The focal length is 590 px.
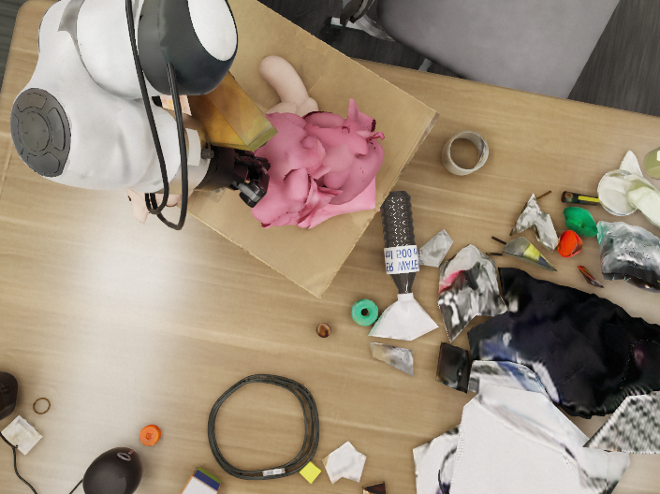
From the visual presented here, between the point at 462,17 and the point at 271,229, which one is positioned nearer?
the point at 271,229

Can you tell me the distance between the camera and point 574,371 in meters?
1.128

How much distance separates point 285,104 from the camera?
90.0 cm

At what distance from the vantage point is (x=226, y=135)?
1.992 ft

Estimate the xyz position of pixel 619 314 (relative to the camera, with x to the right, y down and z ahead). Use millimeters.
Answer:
(564, 132, 1158)

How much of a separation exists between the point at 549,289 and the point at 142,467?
0.846 meters

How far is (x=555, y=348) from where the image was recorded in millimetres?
1123

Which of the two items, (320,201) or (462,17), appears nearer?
(320,201)

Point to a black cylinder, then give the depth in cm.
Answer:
(1,386), 107.8 cm

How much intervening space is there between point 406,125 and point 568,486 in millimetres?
760

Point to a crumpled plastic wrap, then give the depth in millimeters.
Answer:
[622, 242], 1126 millimeters

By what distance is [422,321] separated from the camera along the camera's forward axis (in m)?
1.165

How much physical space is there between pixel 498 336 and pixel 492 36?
2.235ft

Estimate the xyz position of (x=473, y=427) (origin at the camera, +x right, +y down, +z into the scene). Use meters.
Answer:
(0.269, 0.339, 1.120)

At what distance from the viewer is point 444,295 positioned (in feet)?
3.808

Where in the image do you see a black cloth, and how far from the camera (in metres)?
(585, 372), 1.113 metres

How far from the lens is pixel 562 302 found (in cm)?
114.5

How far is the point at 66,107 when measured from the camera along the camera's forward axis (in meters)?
0.468

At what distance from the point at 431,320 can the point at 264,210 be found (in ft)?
1.666

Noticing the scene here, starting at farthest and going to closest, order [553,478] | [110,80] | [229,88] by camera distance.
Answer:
[553,478] → [229,88] → [110,80]
